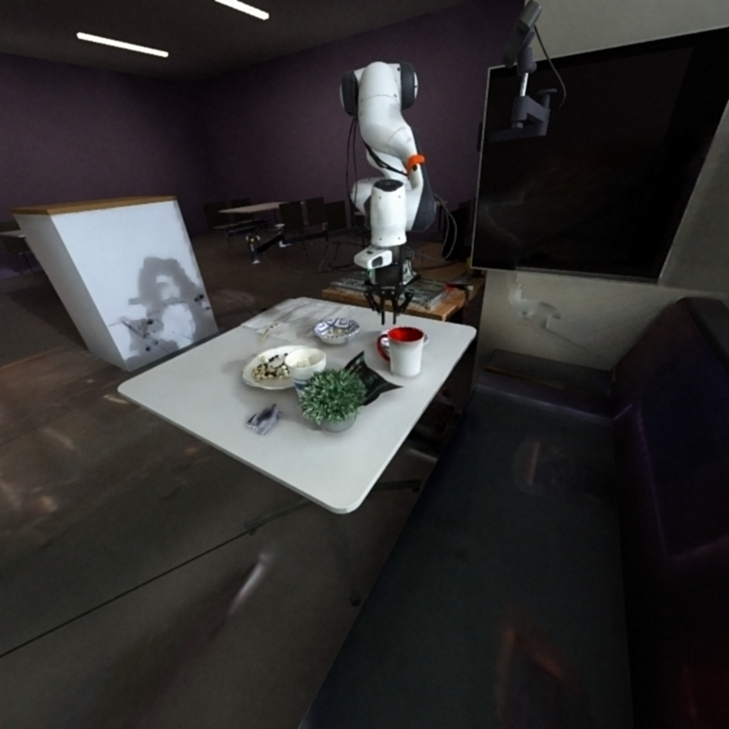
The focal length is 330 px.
What's the camera's distance to the patterned bowl at (351, 326), in inches? Reply in plain English.
The distance from the camera to the patterned bowl at (351, 326) is 42.1 inches.
camera to the green potted plant at (339, 410) distance pls
Measure in inches. Reply in plain English.
The green potted plant at (339, 410) is at a depth of 24.5 inches.
Is the large white paper towel at (256, 322) less than 30 inches out from the lens? Reply YES or NO.
NO
what depth is the spot at pixel (650, 557) at
Measure in inches. Reply in plain English.
The photo places the spot at pixel (650, 557) at a depth of 23.4 inches.
The folded white paper towel at (304, 314) or the white plate at (280, 349), which one's closer? Reply in plain English.
Between the white plate at (280, 349) and the folded white paper towel at (304, 314), the one that comes first in depth is the white plate.
